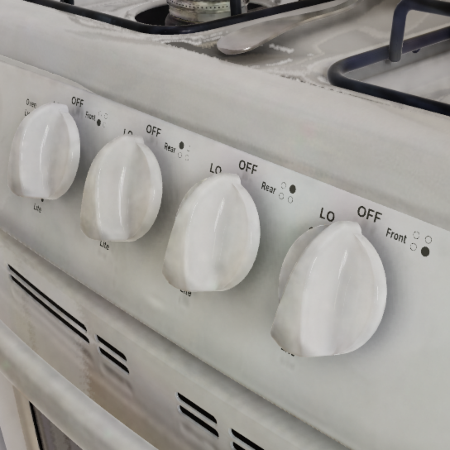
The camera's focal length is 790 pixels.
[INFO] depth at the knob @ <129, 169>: 38.5cm
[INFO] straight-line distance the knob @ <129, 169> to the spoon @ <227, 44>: 7.9cm
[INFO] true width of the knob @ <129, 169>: 3.7cm
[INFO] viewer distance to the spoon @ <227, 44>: 39.4cm
